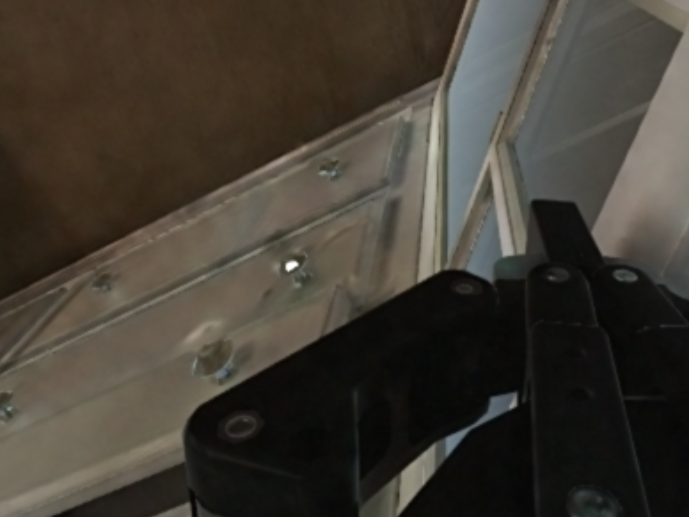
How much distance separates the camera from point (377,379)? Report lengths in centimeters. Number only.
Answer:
10.1
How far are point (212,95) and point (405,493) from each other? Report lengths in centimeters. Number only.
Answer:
94.4
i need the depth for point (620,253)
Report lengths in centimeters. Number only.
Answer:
16.4
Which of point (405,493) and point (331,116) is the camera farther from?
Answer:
point (331,116)
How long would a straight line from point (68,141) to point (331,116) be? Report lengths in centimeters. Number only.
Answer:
50.7
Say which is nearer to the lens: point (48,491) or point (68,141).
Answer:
point (48,491)
